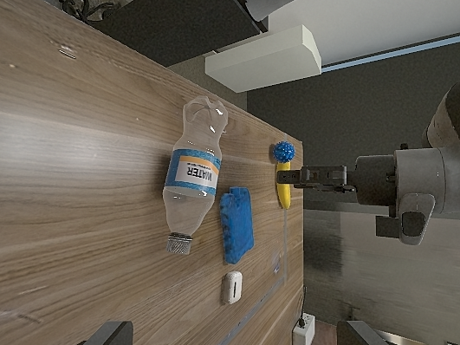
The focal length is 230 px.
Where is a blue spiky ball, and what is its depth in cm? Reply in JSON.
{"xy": [284, 148], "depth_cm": 63.1}
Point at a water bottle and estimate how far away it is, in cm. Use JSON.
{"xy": [202, 133], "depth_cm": 31.3}
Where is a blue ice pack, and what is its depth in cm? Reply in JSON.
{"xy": [241, 237], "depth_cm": 45.9}
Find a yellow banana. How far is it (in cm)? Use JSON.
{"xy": [283, 194], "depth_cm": 67.9}
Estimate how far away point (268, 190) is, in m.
0.637
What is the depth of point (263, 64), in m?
1.694
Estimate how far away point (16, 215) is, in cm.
19.1
